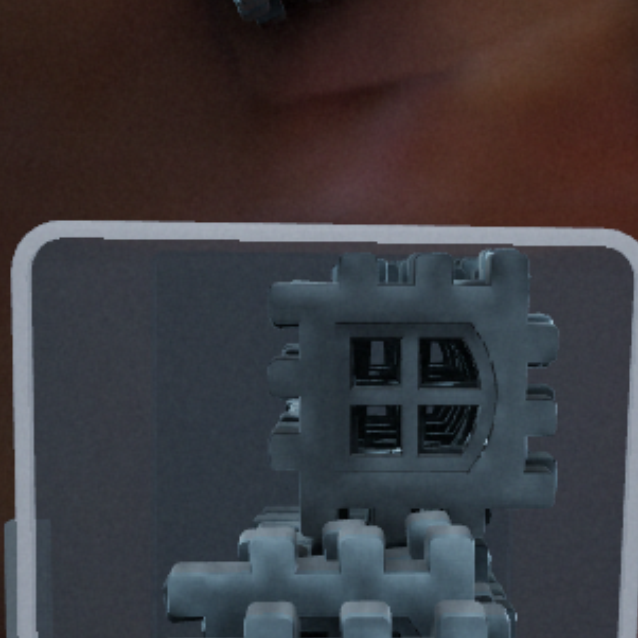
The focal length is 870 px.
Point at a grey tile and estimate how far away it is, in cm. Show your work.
Location: (344, 308)
Opposite edges: (271, 395), (546, 395)
Apparent size = 546 - 271 = 275 px
Physical size ≈ 5.2 cm
Depth = focal length × physical size / apparent size = 870 × 5.2 / 275 = 16.5 cm
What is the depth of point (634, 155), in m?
0.219
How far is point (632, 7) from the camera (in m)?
0.216
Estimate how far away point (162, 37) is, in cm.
21.7
